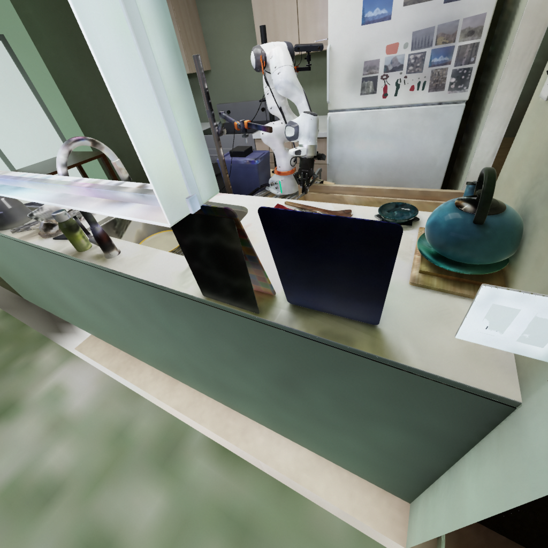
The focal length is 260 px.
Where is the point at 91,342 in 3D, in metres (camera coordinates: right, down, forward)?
(-1.338, 0.505, 1.894)

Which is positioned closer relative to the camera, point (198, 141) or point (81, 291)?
point (198, 141)

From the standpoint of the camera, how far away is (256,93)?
2.66 m

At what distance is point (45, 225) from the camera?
3.878ft

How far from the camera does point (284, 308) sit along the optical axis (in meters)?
0.67

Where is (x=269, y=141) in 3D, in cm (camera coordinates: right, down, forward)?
(-2.5, -71.7, 138.9)

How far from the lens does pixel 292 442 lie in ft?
4.05

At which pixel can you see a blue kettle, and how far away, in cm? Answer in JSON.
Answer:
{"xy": [457, 234], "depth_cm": 60.3}

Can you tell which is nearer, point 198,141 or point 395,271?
point 198,141

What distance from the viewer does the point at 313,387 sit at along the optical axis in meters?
0.77

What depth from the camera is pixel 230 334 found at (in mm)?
798

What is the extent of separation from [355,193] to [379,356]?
0.98 meters

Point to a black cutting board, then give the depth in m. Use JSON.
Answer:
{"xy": [211, 259], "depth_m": 0.601}

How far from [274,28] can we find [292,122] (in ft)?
4.63

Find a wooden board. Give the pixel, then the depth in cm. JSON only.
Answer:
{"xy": [472, 292], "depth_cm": 61.2}

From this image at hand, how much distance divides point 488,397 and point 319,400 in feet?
1.49

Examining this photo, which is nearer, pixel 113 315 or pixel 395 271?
pixel 395 271

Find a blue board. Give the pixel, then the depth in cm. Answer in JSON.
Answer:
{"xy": [347, 272], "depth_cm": 47.7}

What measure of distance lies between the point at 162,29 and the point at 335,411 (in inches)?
36.45

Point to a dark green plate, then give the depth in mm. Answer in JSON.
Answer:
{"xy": [402, 208], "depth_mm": 932}

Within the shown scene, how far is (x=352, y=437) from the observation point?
2.842 feet

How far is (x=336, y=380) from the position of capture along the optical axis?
674 mm
